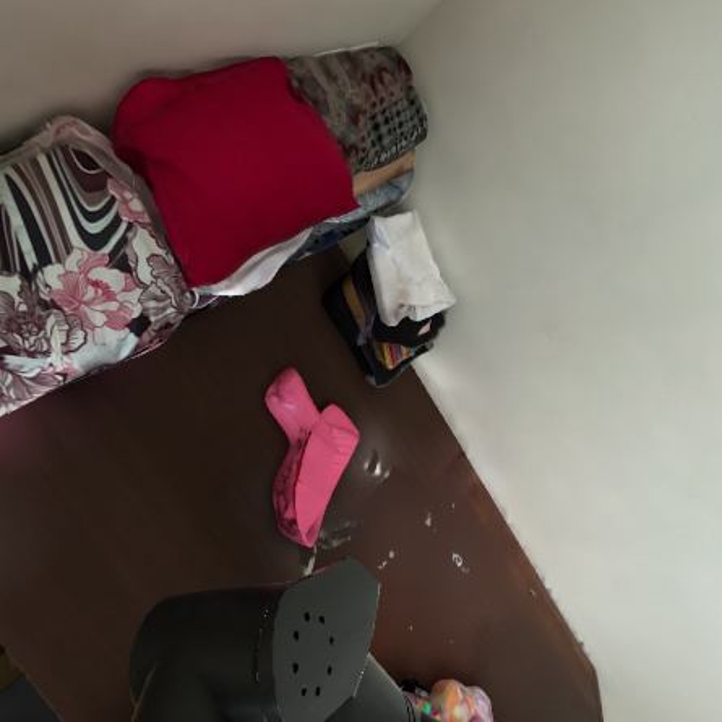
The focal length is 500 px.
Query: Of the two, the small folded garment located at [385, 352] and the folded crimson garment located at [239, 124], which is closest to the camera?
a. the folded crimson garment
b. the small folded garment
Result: a. the folded crimson garment
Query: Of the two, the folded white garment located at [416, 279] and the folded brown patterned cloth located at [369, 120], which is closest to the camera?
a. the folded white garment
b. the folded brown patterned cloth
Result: b. the folded brown patterned cloth
